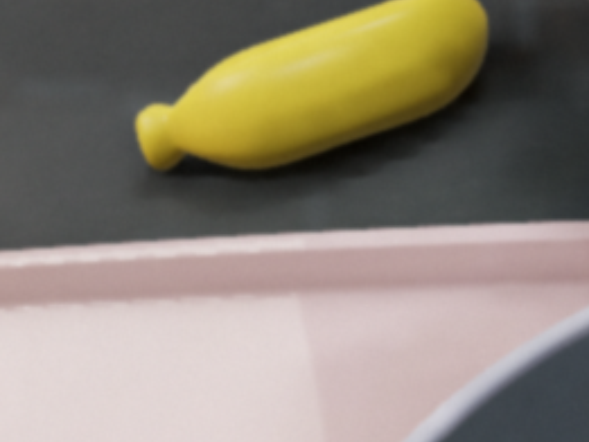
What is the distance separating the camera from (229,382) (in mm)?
348

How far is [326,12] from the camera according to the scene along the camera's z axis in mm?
481

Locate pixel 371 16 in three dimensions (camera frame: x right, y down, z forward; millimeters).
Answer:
(19, -50, 402)

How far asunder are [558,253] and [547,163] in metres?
0.050

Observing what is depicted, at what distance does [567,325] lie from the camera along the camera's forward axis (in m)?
0.169

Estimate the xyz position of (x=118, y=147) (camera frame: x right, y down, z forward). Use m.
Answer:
(-0.047, -0.020, 0.446)

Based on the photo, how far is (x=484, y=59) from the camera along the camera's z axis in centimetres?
43.7

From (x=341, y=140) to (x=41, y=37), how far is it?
5.60 inches

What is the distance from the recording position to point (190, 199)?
0.416m

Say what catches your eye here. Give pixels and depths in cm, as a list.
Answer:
- yellow banana (391, 89): 40.0 cm

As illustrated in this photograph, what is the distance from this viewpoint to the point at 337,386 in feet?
1.108

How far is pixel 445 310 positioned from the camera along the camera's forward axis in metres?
0.350

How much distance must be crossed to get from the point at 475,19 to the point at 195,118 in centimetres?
7.6

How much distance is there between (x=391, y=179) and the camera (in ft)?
1.315
